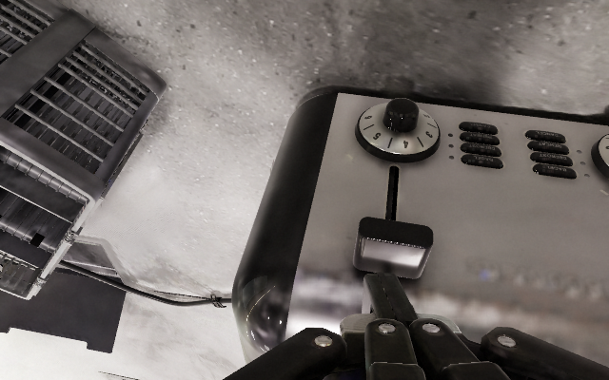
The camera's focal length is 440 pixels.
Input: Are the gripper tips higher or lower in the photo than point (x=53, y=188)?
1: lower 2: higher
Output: 1
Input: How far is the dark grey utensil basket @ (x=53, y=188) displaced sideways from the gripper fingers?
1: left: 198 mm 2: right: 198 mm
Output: 1
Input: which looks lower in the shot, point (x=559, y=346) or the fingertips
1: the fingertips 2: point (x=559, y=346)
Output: 2
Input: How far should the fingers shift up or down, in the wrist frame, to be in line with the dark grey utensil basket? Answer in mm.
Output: Up: 9 mm
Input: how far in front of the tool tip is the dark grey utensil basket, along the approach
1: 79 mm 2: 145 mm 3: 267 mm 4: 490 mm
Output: 2
